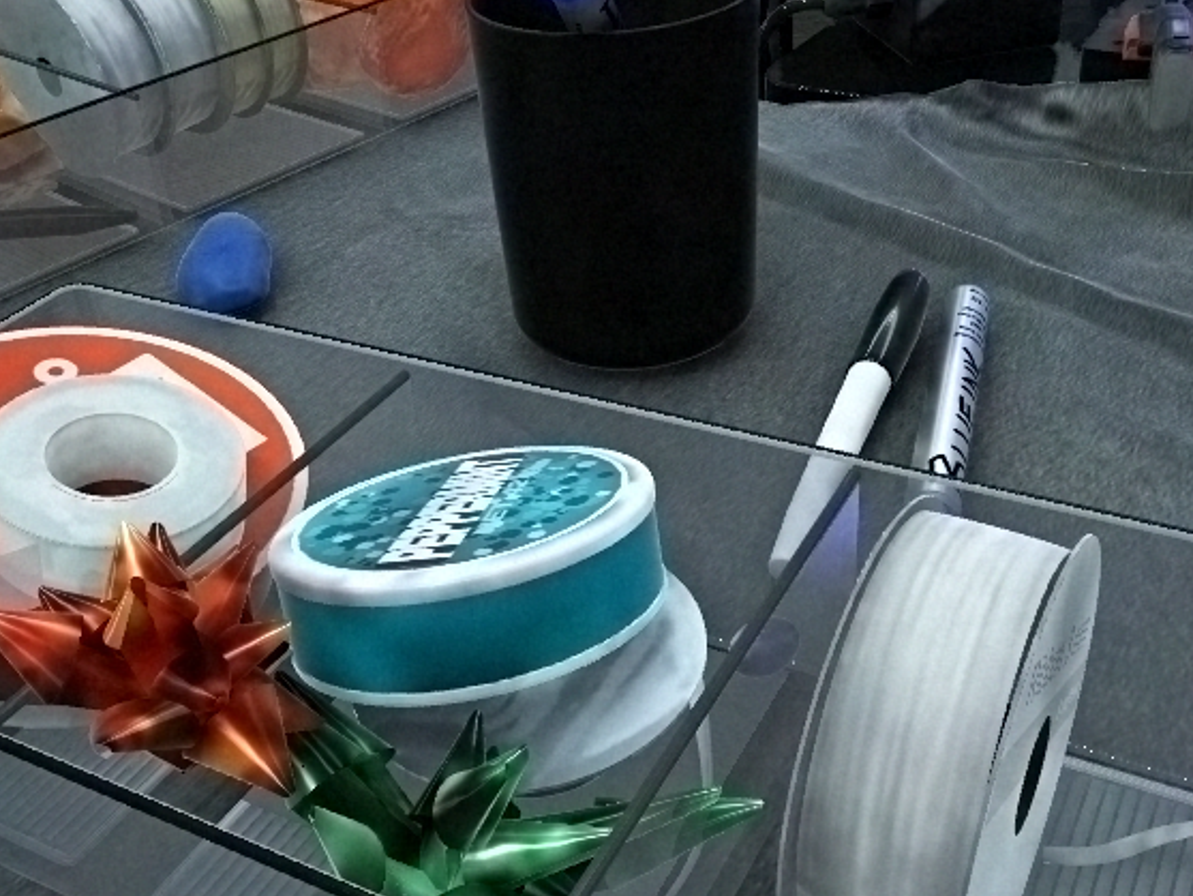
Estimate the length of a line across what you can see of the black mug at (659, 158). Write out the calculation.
Physical size ≈ 7.7 cm
Edges: (488, 158), (758, 158)
Apparent size = 758 - 488 = 270 px
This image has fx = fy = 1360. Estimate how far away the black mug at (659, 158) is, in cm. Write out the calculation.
Distance = focal length · physical size / apparent size = 1360 · 7.7 / 270 = 38.8 cm
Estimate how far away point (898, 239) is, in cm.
47.3
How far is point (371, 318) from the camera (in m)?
0.457
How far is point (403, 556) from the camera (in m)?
0.249
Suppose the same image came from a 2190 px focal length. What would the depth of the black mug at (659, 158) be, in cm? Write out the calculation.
Distance = focal length · physical size / apparent size = 2190 · 7.7 / 270 = 62.5 cm
